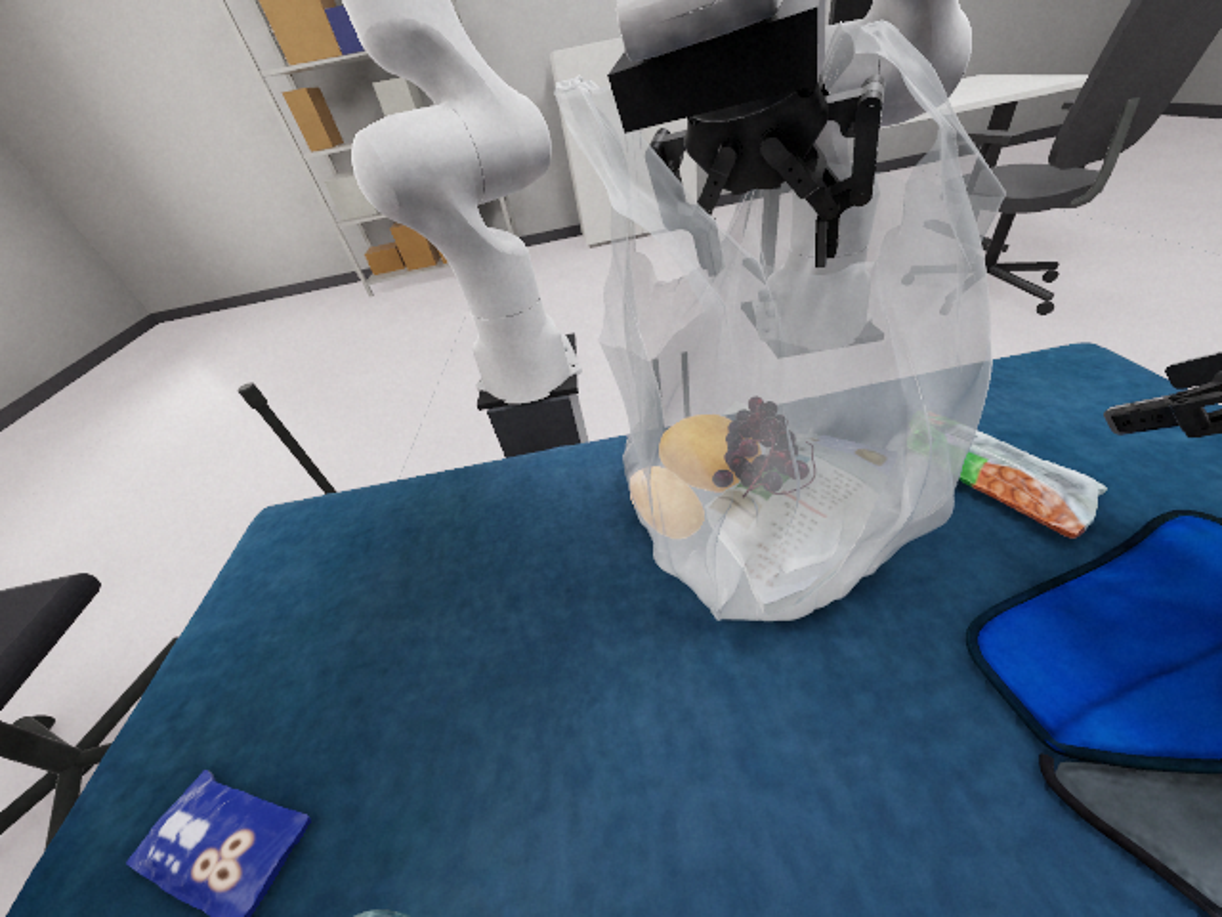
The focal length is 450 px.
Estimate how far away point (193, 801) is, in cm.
36.1
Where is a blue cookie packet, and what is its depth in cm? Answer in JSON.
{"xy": [243, 858], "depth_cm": 32.7}
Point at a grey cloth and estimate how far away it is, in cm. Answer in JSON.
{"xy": [1180, 837], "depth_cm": 27.1}
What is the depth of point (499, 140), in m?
0.551
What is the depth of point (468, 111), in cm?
53.3
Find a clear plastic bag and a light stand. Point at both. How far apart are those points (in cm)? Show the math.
Clear plastic bag: at (871, 425), depth ≈ 30.7 cm
Light stand: at (289, 442), depth ≈ 108.8 cm
Gap in the image plane ≈ 94.7 cm
Depth gap = 108.8 - 30.7 = 78.1 cm
Straight-line distance = √(gap in the image plane² + depth gap²) = √(94.7² + 78.1²) = 122.8 cm
